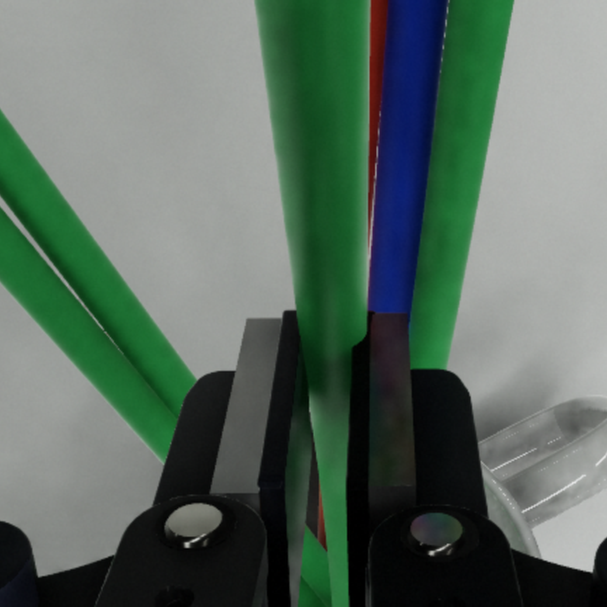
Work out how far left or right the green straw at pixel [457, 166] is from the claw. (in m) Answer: 0.017 m to the right
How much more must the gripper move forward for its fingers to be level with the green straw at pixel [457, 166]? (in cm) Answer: ~3.6 cm
